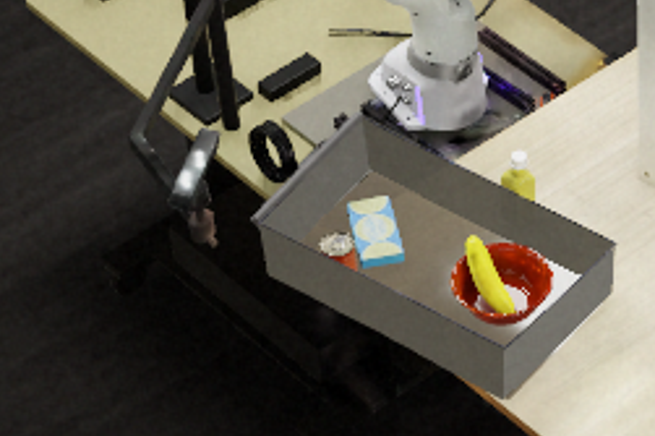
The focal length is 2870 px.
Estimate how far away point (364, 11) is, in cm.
530.9
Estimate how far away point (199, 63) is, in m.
5.085
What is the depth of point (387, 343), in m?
5.665
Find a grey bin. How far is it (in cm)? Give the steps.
Location: (397, 304)
Edges: (291, 177), (576, 330)
Size in the image = √((576 − 291)² + (330 − 177)²) = 323 px
True size ≈ 51.9 cm
Distance = focal length × true size ÷ size in the image = 2870 × 51.9 ÷ 323 = 461.2 cm
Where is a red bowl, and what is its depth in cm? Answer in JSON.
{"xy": [531, 288], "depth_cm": 446.3}
